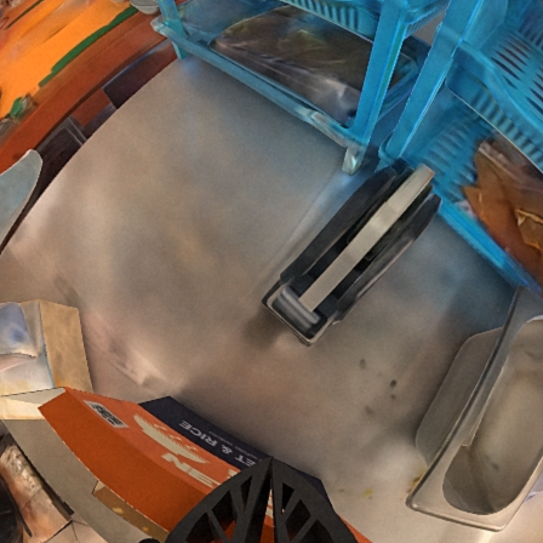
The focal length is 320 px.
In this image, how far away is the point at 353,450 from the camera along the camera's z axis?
25.2 cm

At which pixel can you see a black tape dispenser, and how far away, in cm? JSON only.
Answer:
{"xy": [326, 292], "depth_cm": 20.1}

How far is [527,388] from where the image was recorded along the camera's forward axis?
0.206m

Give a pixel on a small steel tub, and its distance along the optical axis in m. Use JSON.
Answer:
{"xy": [484, 451], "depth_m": 0.213}

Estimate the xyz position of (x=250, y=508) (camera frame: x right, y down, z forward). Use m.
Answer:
(-0.008, 0.074, 0.079)

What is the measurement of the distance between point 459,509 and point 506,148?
1.192 ft

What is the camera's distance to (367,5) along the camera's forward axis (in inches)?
4.98

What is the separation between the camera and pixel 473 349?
226 mm

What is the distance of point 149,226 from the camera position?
30.3 centimetres

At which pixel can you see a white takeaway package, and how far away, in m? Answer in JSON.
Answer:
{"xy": [38, 344], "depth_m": 0.220}

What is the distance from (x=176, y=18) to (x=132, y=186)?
21.5cm

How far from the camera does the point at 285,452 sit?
25.6 cm

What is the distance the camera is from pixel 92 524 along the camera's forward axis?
244mm

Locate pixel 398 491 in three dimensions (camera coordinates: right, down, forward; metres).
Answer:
(0.119, 0.218, 0.240)

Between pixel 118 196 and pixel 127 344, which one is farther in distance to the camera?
pixel 118 196

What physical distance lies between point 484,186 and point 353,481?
12.88 inches

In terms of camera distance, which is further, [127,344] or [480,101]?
[127,344]

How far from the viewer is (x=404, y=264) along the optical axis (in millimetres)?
281

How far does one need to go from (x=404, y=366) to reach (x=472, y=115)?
31.0 centimetres

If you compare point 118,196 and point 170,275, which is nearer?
point 170,275
